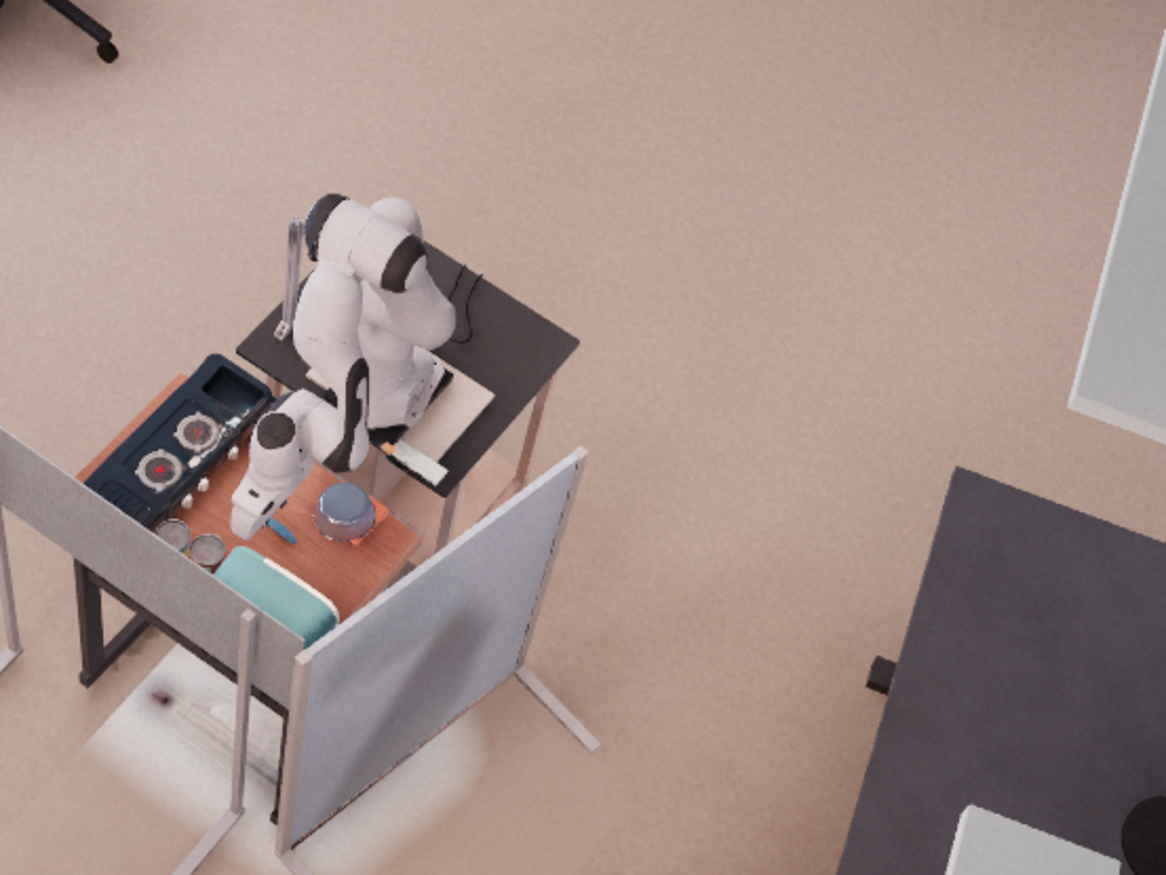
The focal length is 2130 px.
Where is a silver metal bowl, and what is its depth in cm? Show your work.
Position in the image: (353, 511)
Edge pixels: (314, 512), (375, 512)
Size in pixels = 375 - 314 = 61 px
Physical size ≈ 11.5 cm
Depth = focal length × physical size / size in pixels = 2130 × 11.5 / 61 = 401.6 cm
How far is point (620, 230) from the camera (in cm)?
545.8
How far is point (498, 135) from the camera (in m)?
5.57
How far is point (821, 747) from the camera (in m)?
4.77
